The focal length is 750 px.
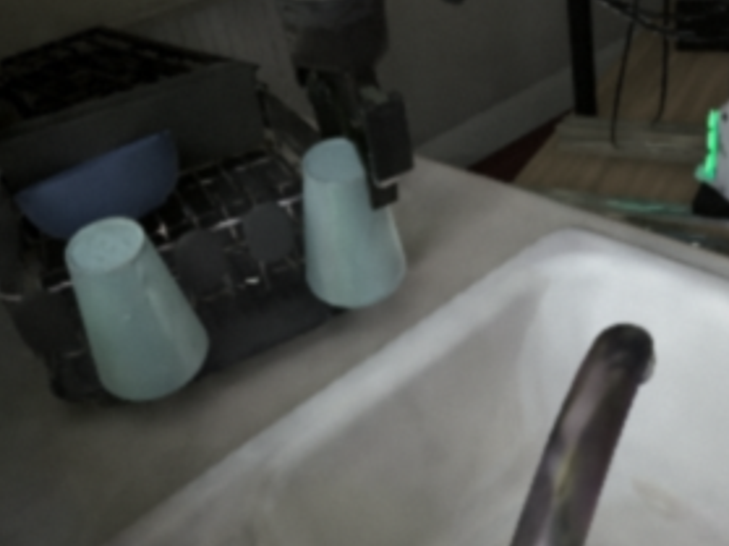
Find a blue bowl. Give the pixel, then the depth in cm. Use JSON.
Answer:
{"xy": [139, 186], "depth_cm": 73.2}

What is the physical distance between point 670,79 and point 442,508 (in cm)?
83.1

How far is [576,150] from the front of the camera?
1.023 m

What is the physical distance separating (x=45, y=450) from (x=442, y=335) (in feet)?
1.089

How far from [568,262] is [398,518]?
25.9cm

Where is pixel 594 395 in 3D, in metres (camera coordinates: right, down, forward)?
(0.103, 0.054, 0.342)

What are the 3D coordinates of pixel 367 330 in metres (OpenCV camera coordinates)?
(0.003, 0.049, 0.668)

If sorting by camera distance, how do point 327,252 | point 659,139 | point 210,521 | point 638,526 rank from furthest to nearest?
point 659,139 > point 638,526 > point 327,252 > point 210,521

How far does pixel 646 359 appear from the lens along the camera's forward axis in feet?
1.159

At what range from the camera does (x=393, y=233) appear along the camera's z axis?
0.625 m

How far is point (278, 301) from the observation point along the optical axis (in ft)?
2.270

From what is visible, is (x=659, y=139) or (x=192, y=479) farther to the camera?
(x=659, y=139)

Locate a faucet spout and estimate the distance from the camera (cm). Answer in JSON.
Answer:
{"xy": [602, 393], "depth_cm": 34.1}

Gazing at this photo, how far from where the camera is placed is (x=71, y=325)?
585 mm

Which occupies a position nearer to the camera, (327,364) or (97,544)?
(97,544)

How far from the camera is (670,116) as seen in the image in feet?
3.488

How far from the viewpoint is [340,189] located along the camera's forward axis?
1.838ft

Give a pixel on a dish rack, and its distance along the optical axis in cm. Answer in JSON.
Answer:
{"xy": [265, 233], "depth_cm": 61.6}

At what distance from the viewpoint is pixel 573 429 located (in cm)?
33.5

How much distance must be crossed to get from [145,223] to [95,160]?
0.297 feet

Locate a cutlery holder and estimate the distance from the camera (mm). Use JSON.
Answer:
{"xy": [53, 144], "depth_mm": 829}
